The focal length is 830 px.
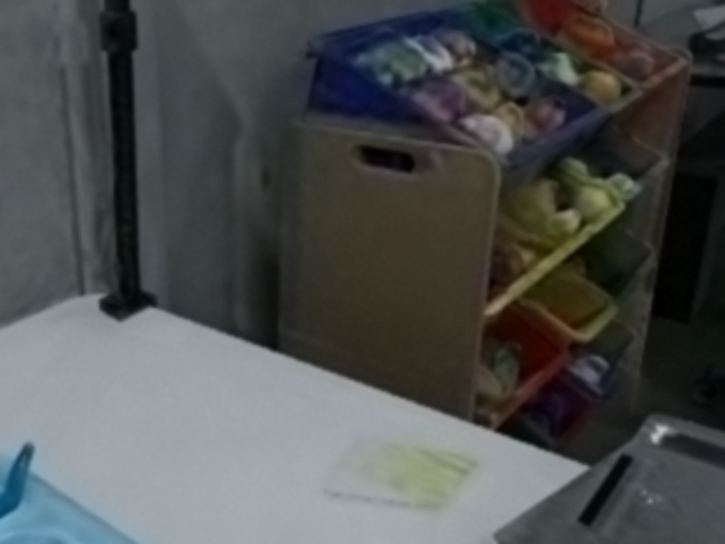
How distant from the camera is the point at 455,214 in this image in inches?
41.18

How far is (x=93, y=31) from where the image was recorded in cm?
82.5

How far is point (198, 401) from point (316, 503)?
161 mm

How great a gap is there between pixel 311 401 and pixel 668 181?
127.1cm

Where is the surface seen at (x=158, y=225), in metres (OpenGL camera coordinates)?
(-0.284, 0.065, -1.125)

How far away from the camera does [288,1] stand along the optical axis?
51.33 inches

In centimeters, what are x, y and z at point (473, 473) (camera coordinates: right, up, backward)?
(7.5, -14.8, -65.5)

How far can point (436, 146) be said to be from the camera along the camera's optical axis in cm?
102.9

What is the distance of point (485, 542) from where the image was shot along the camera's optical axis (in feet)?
1.924

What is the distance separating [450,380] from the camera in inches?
44.43

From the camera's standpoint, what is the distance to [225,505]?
59.2 centimetres

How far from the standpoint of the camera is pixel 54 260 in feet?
2.797
